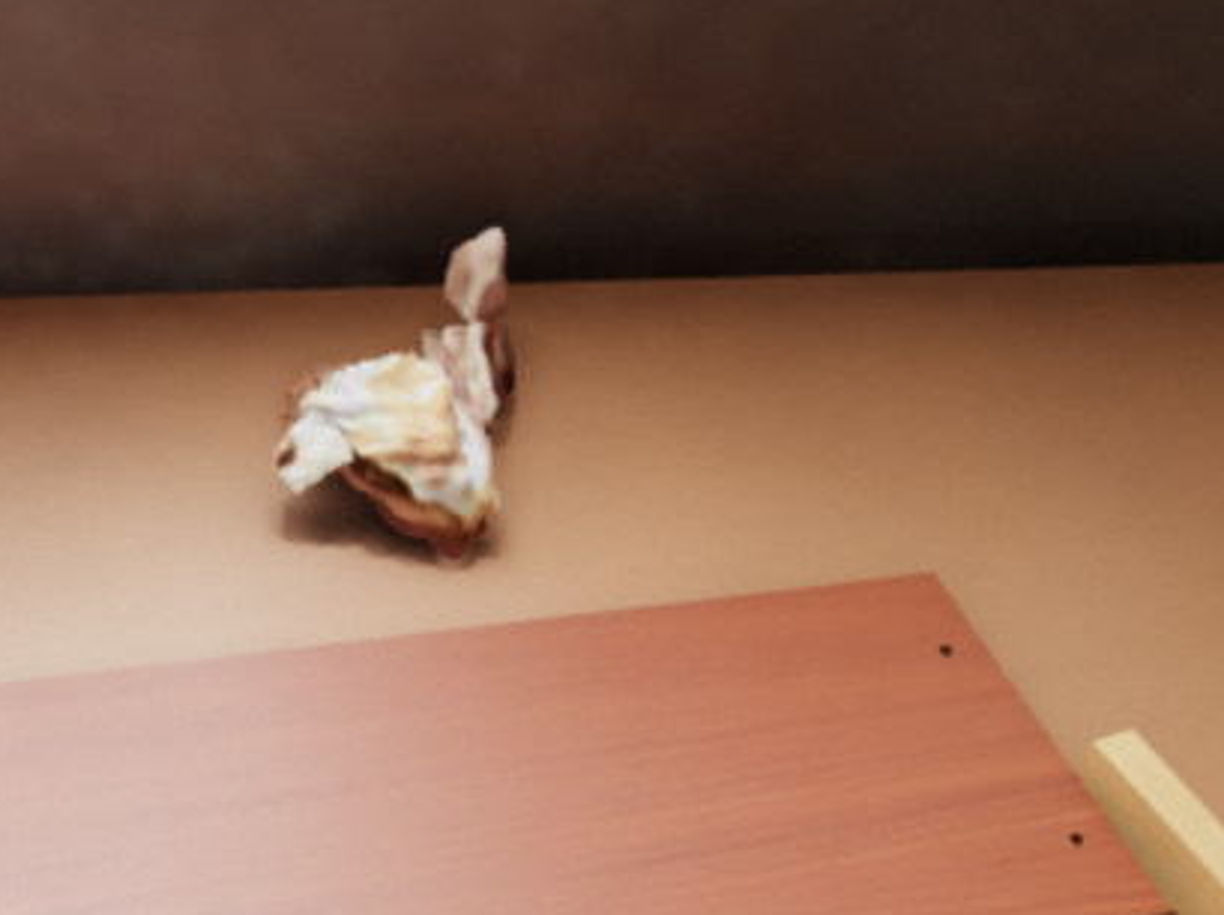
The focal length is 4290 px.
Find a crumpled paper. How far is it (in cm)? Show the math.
Position in the image: (417, 473)
Edges: (305, 373), (508, 399)
Span in the image = √((508 − 305)² + (399 − 373)²) = 205 px
Physical span ≈ 9.8 cm
Depth = focal length × physical span / span in the image = 4290 × 9.8 / 205 = 205.1 cm
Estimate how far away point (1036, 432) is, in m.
2.23
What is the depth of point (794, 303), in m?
2.25
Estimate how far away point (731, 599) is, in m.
2.02
